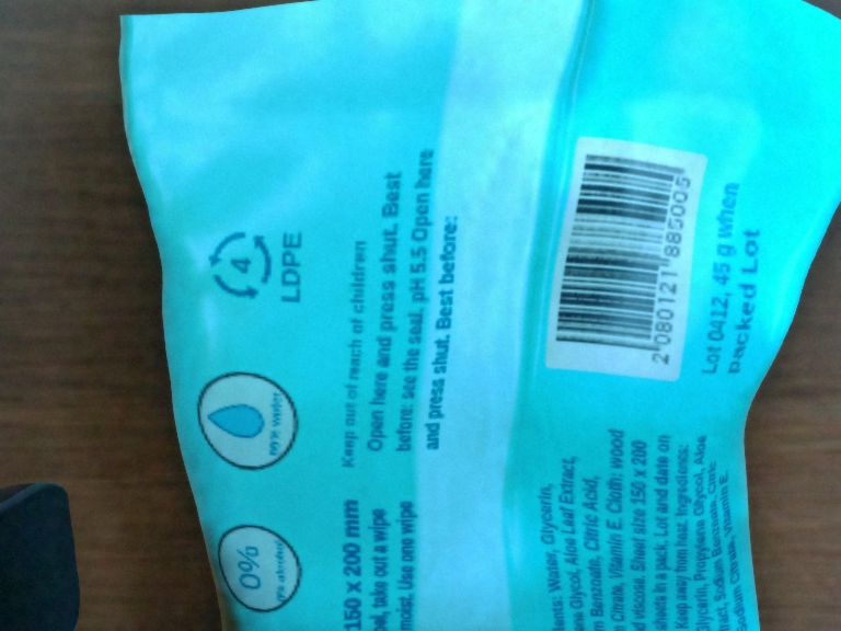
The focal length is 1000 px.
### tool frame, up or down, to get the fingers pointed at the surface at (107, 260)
Up.

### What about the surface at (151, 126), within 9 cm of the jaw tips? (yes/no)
Yes.

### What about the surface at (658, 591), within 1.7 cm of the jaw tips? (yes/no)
No.

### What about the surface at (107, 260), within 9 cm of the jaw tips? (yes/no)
Yes.

